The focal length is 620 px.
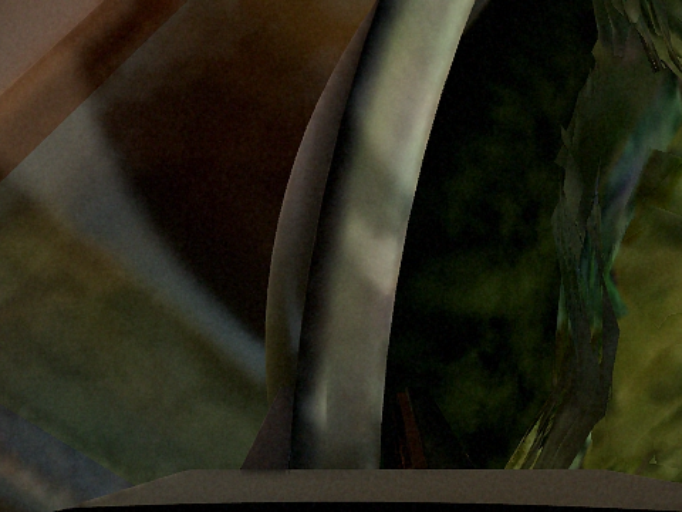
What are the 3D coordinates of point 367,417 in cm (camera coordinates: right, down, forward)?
(0.4, 2.5, 9.8)

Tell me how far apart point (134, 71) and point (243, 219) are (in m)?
0.084

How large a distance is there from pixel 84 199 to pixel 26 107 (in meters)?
0.043

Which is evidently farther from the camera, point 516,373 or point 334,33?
point 334,33

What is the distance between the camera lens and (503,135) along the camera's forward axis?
0.159m

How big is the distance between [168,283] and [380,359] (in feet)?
0.699

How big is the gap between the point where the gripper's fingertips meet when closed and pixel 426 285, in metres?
0.045

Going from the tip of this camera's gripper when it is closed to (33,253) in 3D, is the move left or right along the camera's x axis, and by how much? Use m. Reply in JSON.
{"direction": "left", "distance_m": 0.131}

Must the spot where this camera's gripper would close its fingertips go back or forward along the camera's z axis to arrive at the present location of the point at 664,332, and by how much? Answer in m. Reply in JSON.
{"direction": "forward", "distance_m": 0.031}

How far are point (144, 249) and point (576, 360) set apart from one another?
21.1 cm

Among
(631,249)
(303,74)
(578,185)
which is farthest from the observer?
(303,74)

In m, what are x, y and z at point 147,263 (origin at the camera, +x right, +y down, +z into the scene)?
(-0.089, 0.004, 0.286)

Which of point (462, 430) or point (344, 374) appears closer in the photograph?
point (344, 374)

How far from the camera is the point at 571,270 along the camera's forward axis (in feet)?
0.417

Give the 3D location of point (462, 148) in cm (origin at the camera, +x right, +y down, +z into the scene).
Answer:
(3.1, -2.7, 15.8)

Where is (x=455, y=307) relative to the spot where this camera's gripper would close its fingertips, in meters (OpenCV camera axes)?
(0.026, -0.026, 0.025)

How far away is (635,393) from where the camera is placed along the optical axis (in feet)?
0.541

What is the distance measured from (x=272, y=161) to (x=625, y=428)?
0.204 metres

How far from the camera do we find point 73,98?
25.7 cm

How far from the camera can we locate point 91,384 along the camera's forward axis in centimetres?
27.9

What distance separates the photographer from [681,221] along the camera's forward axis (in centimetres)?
16.2

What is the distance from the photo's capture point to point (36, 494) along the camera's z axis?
0.261 m

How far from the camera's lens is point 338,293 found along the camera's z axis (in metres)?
0.092

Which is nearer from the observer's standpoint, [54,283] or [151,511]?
[151,511]

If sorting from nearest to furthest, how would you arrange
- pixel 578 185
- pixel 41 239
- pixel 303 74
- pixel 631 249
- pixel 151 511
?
pixel 151 511
pixel 578 185
pixel 631 249
pixel 41 239
pixel 303 74

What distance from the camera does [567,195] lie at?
0.120 m

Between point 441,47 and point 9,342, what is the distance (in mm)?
233
